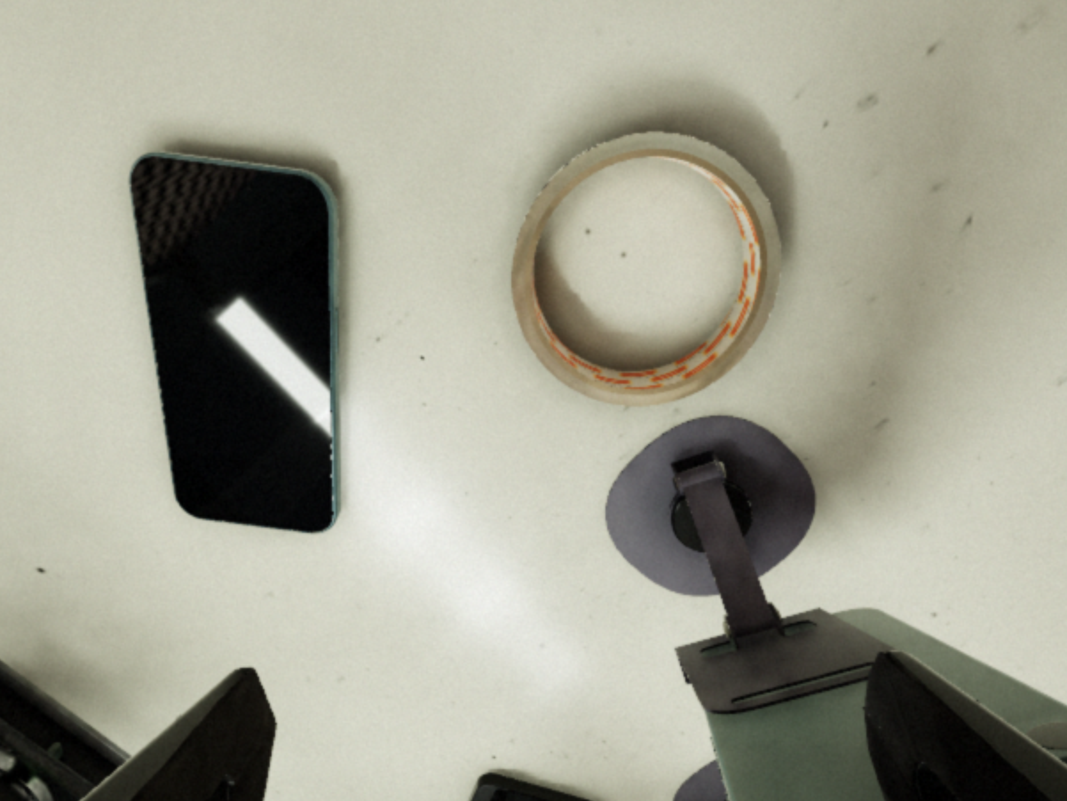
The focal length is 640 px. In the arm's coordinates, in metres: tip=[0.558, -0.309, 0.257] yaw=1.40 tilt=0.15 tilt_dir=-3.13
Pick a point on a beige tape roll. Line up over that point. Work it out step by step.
Beige tape roll: pixel (703, 160)
Going straight down, the gripper lands at: (560, 368)
Offset right in the image ≈ 0.046 m
Offset up in the image ≈ 0.072 m
Image right, in the arm's axes = (cos(yaw), sin(yaw)) = (cos(1.40), sin(1.40)) = (0.170, 0.985)
Image up, in the arm's axes = (-sin(yaw), cos(yaw)) = (-0.985, 0.170)
Move = offset right × image right + offset up × image up = 0.046 × (0.170, 0.985) + 0.072 × (-0.985, 0.170) = (-0.063, 0.058) m
Target = tip + move = (0.558, -0.309) + (-0.063, 0.058) = (0.495, -0.251) m
Distance to move = √((-0.063)² + 0.058²) = 0.086 m
Already lined up (within 0.02 m)? 0.086 ≥ 0.02, so no
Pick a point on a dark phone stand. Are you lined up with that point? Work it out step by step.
Dark phone stand: pixel (712, 521)
Going straight down, the gripper lands at: (560, 368)
Offset right in the image ≈ 0.057 m
Offset up in the image ≈ -0.055 m
Image right, in the arm's axes = (cos(yaw), sin(yaw)) = (cos(1.40), sin(1.40)) = (0.170, 0.985)
Image up, in the arm's axes = (-sin(yaw), cos(yaw)) = (-0.985, 0.170)
Move = offset right × image right + offset up × image up = 0.057 × (0.170, 0.985) + (-0.055) × (-0.985, 0.170) = (0.064, 0.047) m
Target = tip + move = (0.558, -0.309) + (0.064, 0.047) = (0.622, -0.262) m
Distance to move = √(0.064² + 0.047²) = 0.079 m
Lined up (within 0.02 m)? 0.079 ≥ 0.02, so no
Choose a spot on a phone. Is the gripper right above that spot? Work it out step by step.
Phone: pixel (228, 283)
Going straight down, the gripper lands at: (560, 368)
Offset right in the image ≈ -0.121 m
Offset up in the image ≈ 0.040 m
Image right, in the arm's axes = (cos(yaw), sin(yaw)) = (cos(1.40), sin(1.40)) = (0.170, 0.985)
Image up, in the arm's axes = (-sin(yaw), cos(yaw)) = (-0.985, 0.170)
Move = offset right × image right + offset up × image up = -0.121 × (0.170, 0.985) + 0.040 × (-0.985, 0.170) = (-0.060, -0.112) m
Target = tip + move = (0.558, -0.309) + (-0.060, -0.112) = (0.498, -0.421) m
Distance to move = √((-0.060)² + (-0.112)²) = 0.127 m
Lined up (within 0.02 m)? 0.127 ≥ 0.02, so no
